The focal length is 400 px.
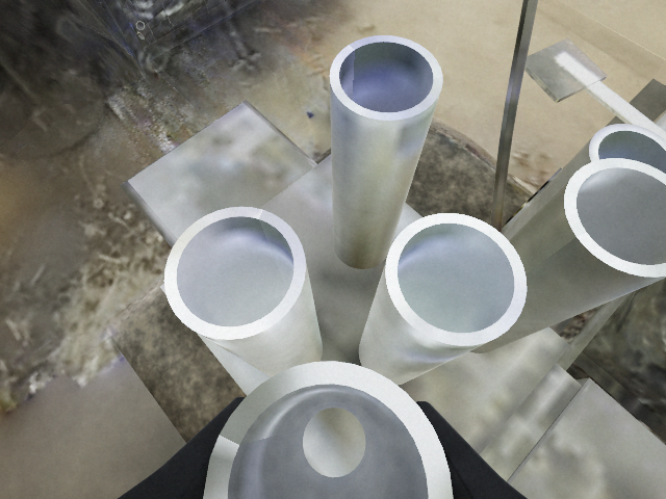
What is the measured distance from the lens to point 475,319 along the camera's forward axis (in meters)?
0.160

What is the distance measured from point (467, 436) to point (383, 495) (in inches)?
6.70

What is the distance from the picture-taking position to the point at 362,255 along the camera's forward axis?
27.8cm

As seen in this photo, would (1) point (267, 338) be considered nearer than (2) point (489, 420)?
Yes

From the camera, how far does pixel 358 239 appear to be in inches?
10.05

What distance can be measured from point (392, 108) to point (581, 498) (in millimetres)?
275

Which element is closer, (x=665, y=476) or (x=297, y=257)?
(x=297, y=257)

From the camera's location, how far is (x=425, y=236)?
0.464 ft

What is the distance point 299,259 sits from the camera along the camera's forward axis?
130 millimetres

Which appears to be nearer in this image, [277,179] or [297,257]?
[297,257]

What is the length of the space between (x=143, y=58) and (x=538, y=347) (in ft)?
5.739

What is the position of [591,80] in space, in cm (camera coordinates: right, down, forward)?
(30.4, -19.9, 46.8)

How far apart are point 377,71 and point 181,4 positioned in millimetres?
1672

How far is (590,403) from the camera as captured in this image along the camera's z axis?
0.282 metres

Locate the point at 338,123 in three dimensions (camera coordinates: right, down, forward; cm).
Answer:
(0.2, -5.3, 16.8)

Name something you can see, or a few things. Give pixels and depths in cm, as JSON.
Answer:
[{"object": "tube", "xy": [263, 314], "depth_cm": 24.7}]

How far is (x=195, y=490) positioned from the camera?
0.066m

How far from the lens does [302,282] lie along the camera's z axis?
12.7cm
